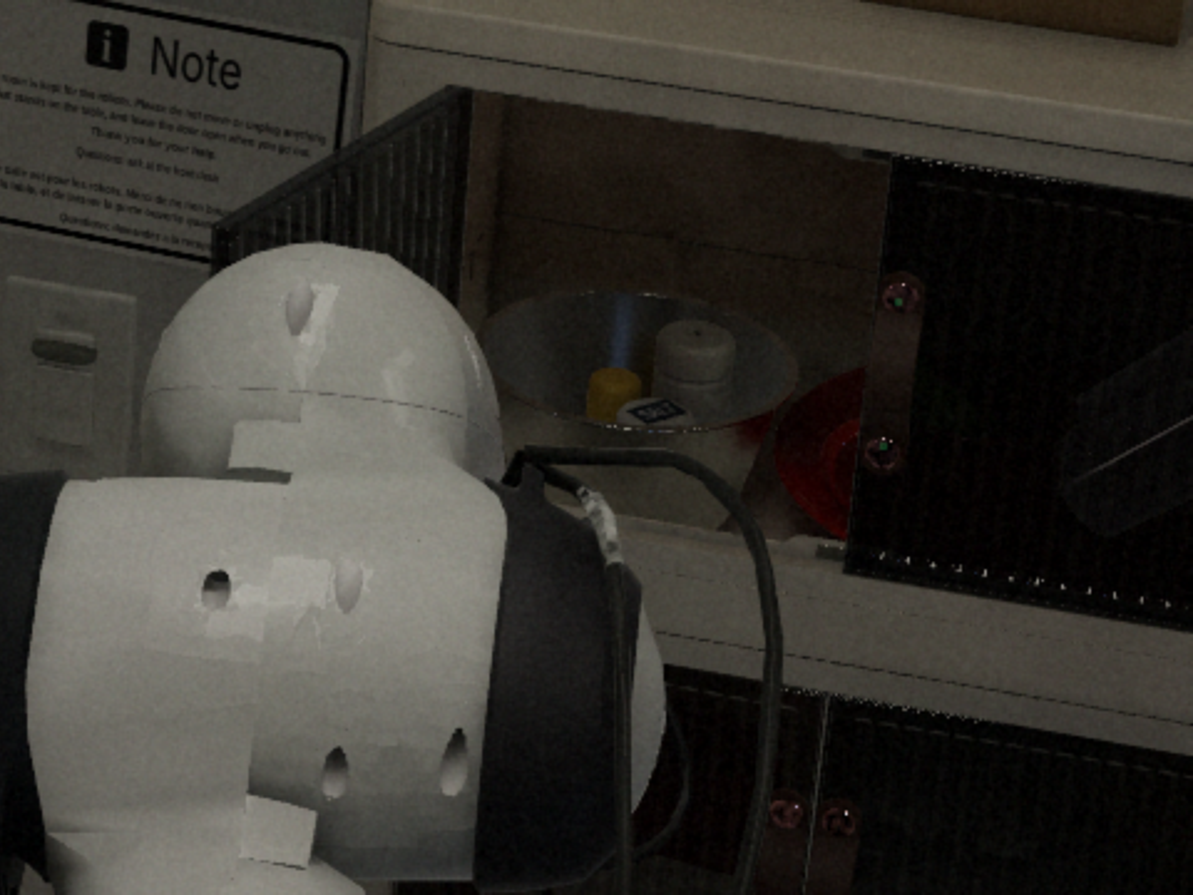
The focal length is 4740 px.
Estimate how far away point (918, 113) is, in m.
2.007
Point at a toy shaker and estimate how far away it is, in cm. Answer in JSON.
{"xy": [682, 361], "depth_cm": 220.2}
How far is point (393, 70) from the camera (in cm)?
205.9
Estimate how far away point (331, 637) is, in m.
1.270
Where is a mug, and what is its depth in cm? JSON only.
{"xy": [846, 436], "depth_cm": 217.0}
